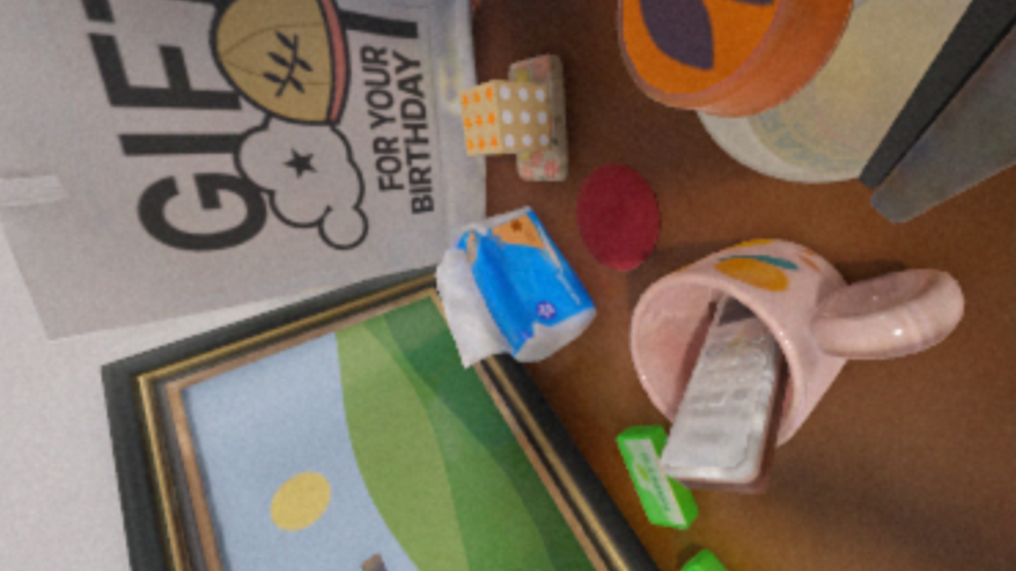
Edge to edge, how wide is the tissue pack near (501, 300)? (in cm) 12.4
Give the depth of the pink mug near (888, 311) relative to the camera. (in cm) 16.2
